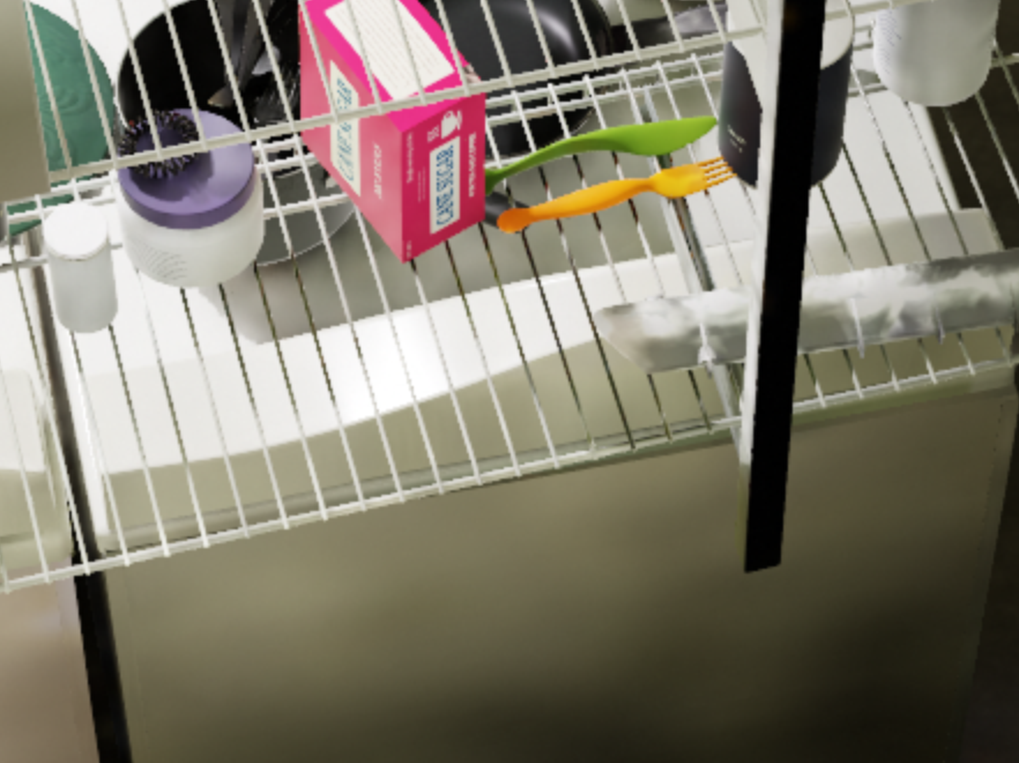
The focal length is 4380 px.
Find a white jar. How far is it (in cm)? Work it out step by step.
Position in the image: (241, 243)
Edges: (122, 240), (262, 224)
Apparent size = √((262 − 122)² + (240 − 224)²) = 141 px
Physical size ≈ 9.1 cm
Distance = focal length × physical size / apparent size = 4380 × 9.1 / 141 = 282.7 cm
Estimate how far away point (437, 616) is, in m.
3.298
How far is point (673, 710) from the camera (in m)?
3.496
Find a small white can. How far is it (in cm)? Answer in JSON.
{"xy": [84, 285], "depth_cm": 279.7}
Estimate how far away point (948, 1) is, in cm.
287.6
